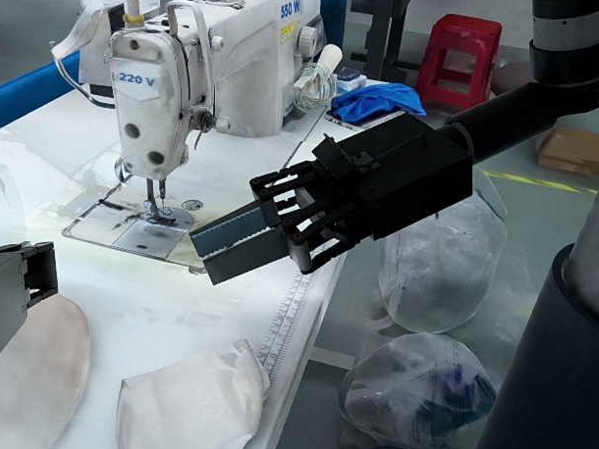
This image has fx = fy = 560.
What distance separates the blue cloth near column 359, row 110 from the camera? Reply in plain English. Close to 37.6 in.
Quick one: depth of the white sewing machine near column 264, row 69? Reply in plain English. Maybe 32.2 in.
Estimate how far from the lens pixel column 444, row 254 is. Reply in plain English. 55.9 in.
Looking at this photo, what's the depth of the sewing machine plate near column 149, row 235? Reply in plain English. I'd estimate 25.2 in.
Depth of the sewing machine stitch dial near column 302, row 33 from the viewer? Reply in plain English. Roughly 34.4 in from the viewpoint.
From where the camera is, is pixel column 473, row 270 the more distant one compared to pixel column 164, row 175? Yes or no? yes
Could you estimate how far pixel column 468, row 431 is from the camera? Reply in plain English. About 47.0 in from the camera.
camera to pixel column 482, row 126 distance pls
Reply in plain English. Approximately 18.4 in.
